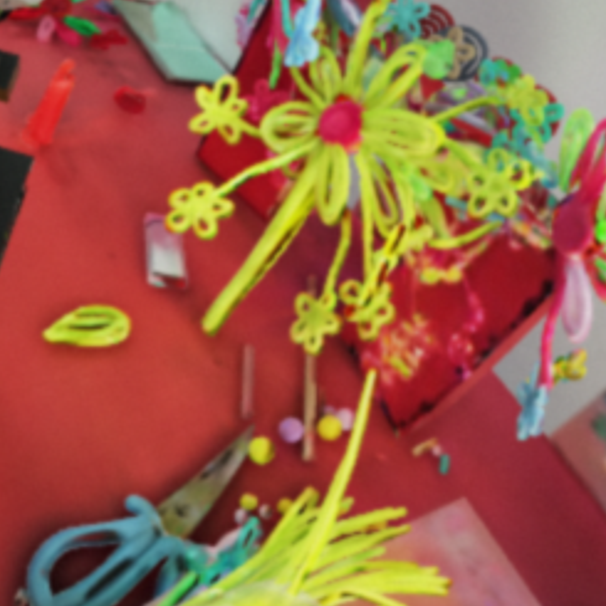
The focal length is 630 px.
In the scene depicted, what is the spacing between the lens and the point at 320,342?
421mm

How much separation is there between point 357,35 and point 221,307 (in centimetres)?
22.6

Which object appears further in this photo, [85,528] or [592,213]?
[592,213]

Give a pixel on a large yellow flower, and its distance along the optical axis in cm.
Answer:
(342, 112), 42.5 cm

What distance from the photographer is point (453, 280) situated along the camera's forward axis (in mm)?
460

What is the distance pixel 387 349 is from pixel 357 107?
19.9cm

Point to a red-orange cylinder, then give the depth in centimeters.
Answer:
[55,100], 51.8 centimeters

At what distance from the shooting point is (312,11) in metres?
0.39

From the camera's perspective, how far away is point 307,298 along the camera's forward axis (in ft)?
1.47

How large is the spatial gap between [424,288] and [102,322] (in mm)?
242

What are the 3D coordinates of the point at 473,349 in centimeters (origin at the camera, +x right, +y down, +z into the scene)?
(12.4, 3.5, 44.8)

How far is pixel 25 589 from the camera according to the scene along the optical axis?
0.29m

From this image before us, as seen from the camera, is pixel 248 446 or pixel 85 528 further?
pixel 248 446

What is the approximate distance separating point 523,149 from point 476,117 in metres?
0.04

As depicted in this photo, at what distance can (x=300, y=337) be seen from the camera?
0.44 m

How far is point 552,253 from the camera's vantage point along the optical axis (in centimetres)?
39.2

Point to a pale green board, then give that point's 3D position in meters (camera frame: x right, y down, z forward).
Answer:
(179,68), at (-0.155, -0.302, 0.762)

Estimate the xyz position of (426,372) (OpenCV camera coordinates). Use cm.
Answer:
(9.6, 5.4, 48.4)

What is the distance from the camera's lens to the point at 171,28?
82.4 centimetres

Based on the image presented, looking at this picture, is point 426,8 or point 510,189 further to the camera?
point 426,8
